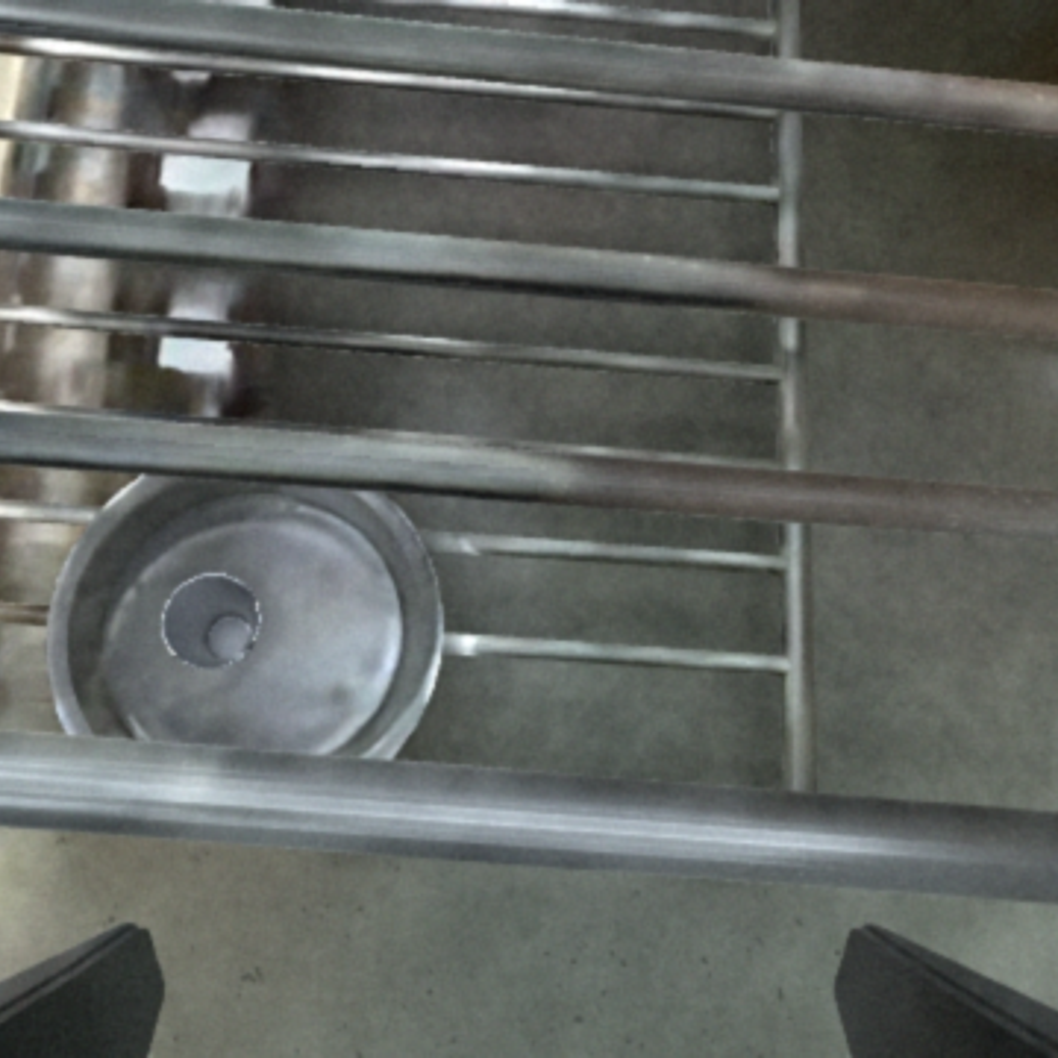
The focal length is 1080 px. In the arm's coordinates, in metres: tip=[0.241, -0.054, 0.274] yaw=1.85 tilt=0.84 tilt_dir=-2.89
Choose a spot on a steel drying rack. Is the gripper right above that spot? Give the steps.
Steel drying rack: pixel (121, 789)
Going straight down, the gripper lands at: (478, 853)
Offset right in the picture ~ -0.097 m
Offset up in the picture ~ 0.017 m
Picture right, in the arm's axes = (cos(yaw), sin(yaw)) = (cos(1.85), sin(1.85)) = (-0.276, 0.961)
Picture up, in the arm's axes = (-sin(yaw), cos(yaw)) = (-0.961, -0.276)
Move = offset right * picture right + offset up * picture up = -0.097 * (-0.276, 0.961) + 0.017 * (-0.961, -0.276) = (0.010, -0.098) m
Target = tip + move = (0.241, -0.054) + (0.010, -0.098) = (0.251, -0.152) m
Length of the move = sqrt(0.010**2 + (-0.098)**2) = 0.099 m
Lined up (within 0.02 m)? 0.099 >= 0.02, so no
